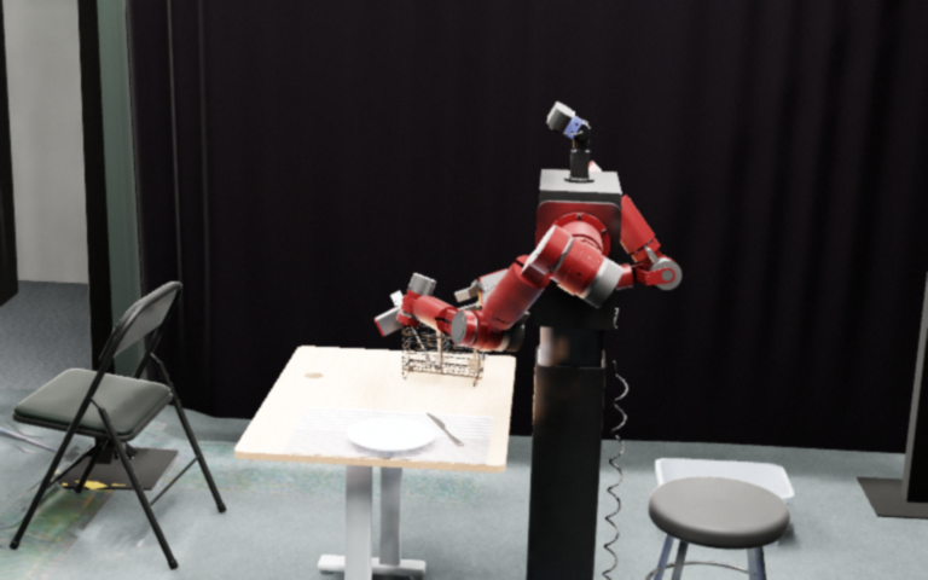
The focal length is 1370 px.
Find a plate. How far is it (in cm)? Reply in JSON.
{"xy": [399, 439], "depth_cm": 309.3}
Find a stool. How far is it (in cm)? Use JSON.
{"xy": [686, 516], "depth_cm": 327.8}
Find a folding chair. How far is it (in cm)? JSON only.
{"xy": [132, 404], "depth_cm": 400.7}
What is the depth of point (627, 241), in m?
3.585
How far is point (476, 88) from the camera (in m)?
4.275
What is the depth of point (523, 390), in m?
4.543
